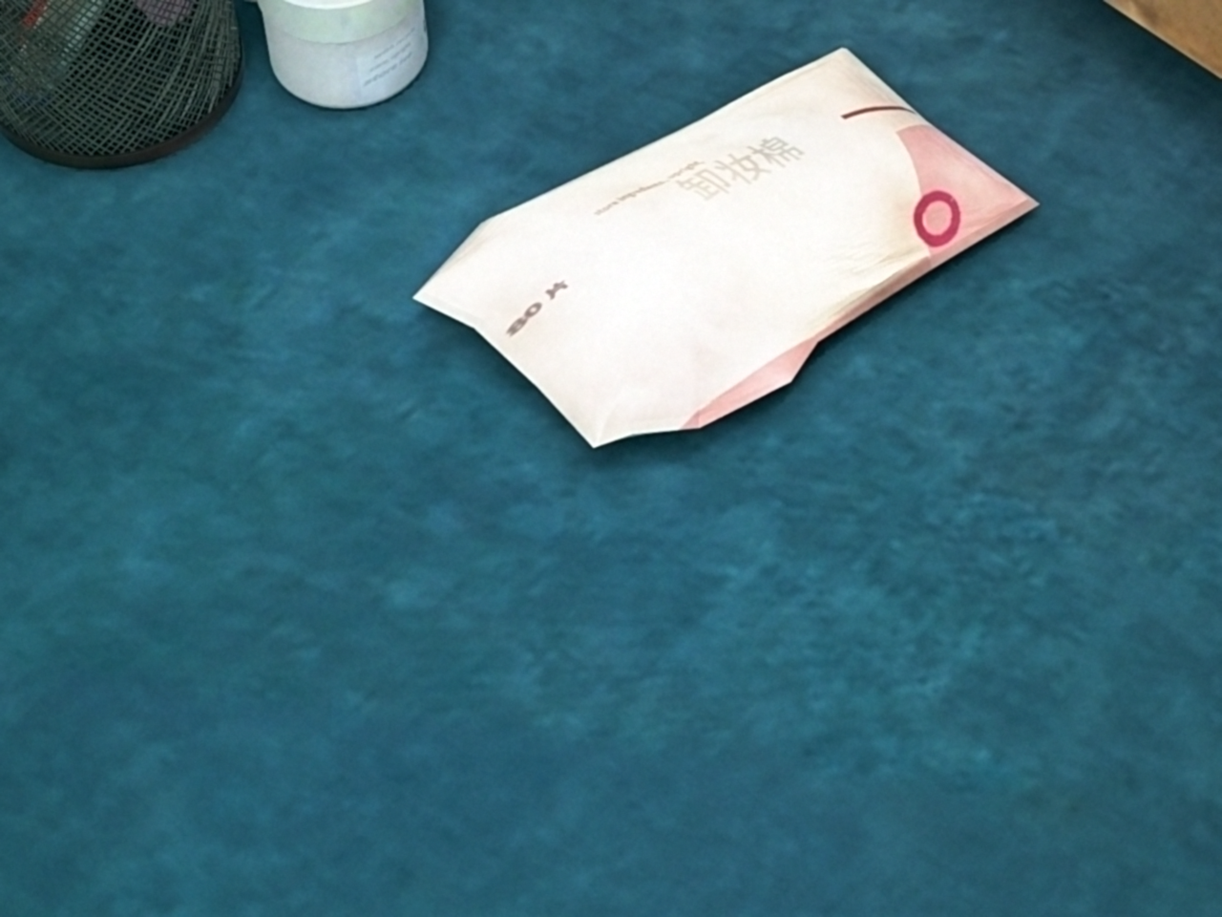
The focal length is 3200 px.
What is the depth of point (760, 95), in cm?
98.2
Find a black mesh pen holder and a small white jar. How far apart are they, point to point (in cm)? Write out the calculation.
Black mesh pen holder: at (152, 103), depth ≈ 98.3 cm
Small white jar: at (346, 80), depth ≈ 100.0 cm
Offset across the image ≈ 5.9 cm
Depth offset = 100.0 - 98.3 = 1.7 cm
Straight-line distance = sqrt(offset across the image^2 + depth offset^2) = sqrt(5.9^2 + 1.7^2) = 6.1 cm
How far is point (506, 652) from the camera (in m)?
0.882
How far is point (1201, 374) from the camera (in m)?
0.933
